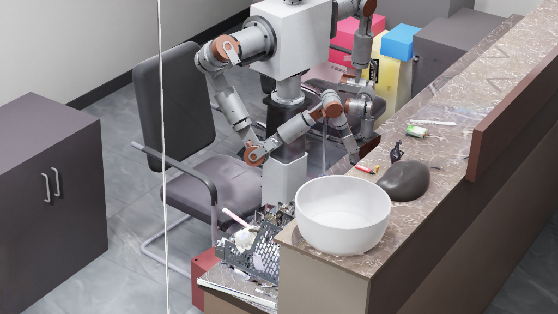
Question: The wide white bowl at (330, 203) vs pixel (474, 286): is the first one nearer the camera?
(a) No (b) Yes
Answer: b

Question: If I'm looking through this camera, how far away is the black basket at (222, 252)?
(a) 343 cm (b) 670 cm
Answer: a

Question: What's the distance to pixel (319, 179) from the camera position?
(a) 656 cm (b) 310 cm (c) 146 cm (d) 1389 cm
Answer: b

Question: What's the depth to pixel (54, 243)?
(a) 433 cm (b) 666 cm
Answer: a

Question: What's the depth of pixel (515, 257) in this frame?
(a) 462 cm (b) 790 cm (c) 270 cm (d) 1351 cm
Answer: a

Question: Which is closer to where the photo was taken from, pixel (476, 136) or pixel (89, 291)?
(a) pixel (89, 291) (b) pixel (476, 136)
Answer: b

